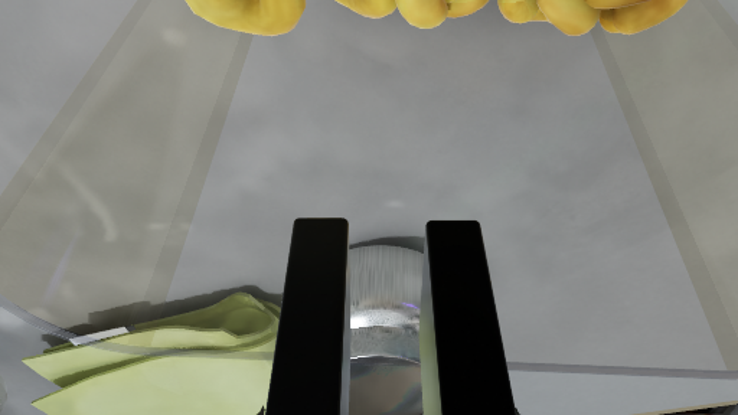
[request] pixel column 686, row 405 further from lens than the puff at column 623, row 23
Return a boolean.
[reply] True
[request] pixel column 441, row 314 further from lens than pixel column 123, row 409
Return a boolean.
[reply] False
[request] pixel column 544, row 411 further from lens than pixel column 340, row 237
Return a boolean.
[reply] True
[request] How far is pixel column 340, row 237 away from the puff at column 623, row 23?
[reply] 13.6 cm.
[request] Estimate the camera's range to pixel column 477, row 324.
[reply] 6.8 cm.
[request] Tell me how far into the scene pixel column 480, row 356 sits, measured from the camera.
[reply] 6.5 cm.
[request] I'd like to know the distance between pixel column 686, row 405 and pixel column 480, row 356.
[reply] 42.0 cm.
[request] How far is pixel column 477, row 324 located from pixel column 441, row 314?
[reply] 0.4 cm.
